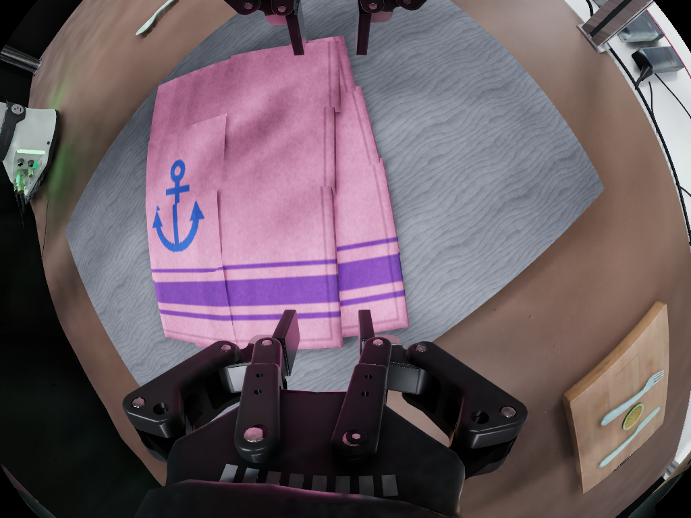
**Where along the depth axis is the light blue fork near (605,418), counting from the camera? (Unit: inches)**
9.2 in.

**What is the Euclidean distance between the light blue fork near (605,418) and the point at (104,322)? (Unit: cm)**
70.4 cm.

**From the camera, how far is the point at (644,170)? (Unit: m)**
0.224 m.

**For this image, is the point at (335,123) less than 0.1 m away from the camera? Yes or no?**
No.

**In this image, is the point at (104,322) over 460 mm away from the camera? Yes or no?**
No.

